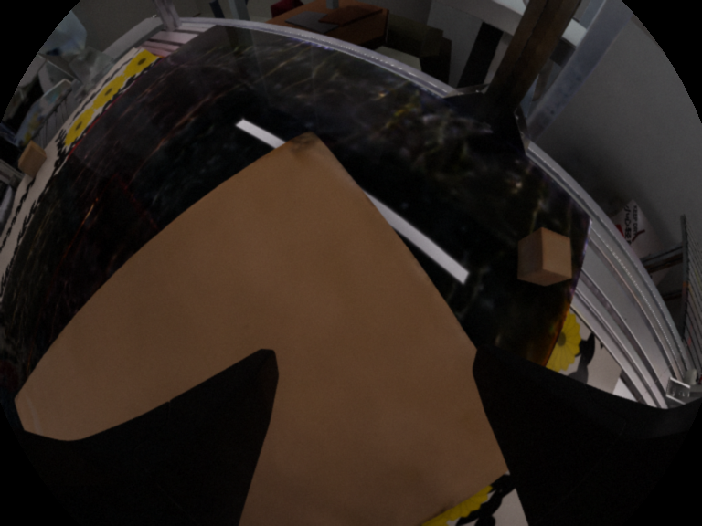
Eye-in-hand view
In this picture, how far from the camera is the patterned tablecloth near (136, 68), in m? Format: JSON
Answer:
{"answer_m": 0.251}
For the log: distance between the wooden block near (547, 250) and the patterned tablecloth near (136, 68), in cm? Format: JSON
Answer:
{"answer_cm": 61.7}
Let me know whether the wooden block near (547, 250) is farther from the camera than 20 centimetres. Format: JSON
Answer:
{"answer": false}
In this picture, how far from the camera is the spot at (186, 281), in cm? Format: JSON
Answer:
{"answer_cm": 15.4}
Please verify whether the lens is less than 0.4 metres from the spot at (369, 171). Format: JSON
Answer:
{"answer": true}
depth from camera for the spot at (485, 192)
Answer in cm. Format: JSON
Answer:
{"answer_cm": 18.1}
